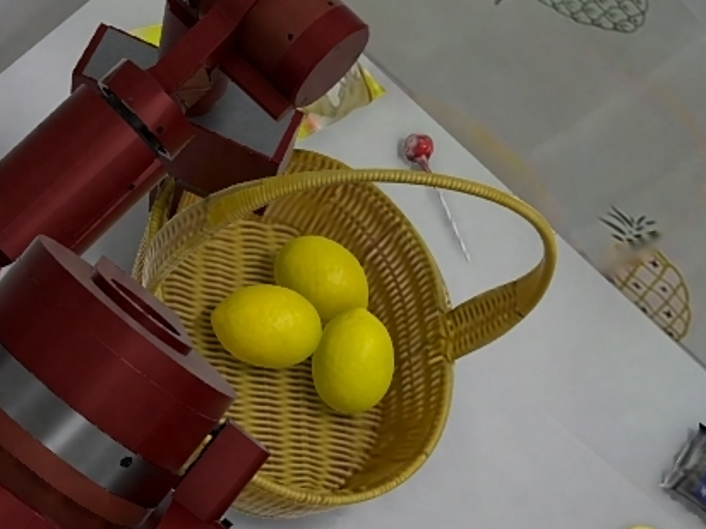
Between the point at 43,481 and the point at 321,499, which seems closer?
the point at 43,481

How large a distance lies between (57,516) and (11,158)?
0.384 meters

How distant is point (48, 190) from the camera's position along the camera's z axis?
827 millimetres

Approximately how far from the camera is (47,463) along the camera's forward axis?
482 mm

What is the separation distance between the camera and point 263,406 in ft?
3.818

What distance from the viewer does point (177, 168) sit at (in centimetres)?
105.5

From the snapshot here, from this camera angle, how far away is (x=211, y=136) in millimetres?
1005

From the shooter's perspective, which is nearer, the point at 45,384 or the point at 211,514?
the point at 45,384

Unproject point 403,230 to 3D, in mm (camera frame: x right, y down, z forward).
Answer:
(38, -26, 1222)

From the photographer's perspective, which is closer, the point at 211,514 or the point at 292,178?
the point at 211,514

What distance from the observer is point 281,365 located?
1155 millimetres

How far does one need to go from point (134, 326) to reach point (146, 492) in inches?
2.12

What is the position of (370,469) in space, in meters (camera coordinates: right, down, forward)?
(0.013, 0.147, 1.164)

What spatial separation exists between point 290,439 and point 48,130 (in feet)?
1.293

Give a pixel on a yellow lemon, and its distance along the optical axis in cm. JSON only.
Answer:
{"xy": [292, 324], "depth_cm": 113.8}

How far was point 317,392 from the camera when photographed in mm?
1192

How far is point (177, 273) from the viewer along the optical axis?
1.181 metres

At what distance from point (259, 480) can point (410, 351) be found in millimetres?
200
